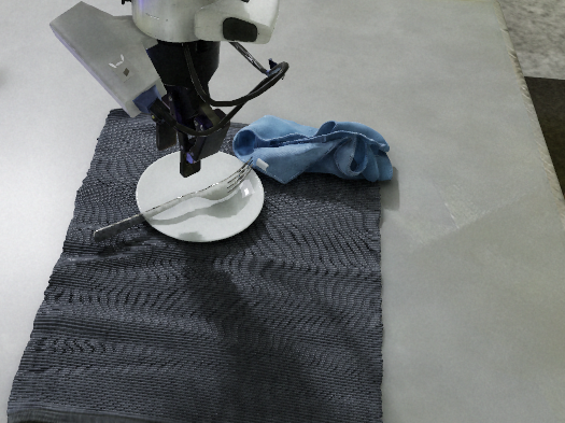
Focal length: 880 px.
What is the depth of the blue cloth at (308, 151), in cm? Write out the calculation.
Real size ≈ 18.2 cm
Edge pixels: (232, 146), (389, 158)
Apparent size = √((389 - 232)² + (158 - 146)²) = 157 px
Distance = focal length × real size / apparent size = 880 × 18.2 / 157 = 102.0 cm
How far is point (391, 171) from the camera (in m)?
1.012
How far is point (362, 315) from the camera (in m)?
0.869
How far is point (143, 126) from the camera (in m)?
1.061
